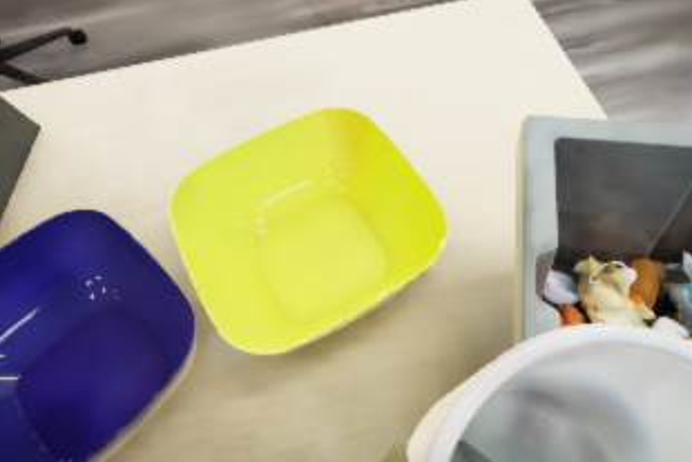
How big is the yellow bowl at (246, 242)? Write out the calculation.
Real span ≈ 20.3 cm
Edge pixels: (192, 283), (419, 170)
Apparent span = √((419 − 192)² + (283 − 170)²) = 254 px
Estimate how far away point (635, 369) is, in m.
0.11
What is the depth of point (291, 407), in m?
0.41
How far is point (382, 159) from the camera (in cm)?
47.0
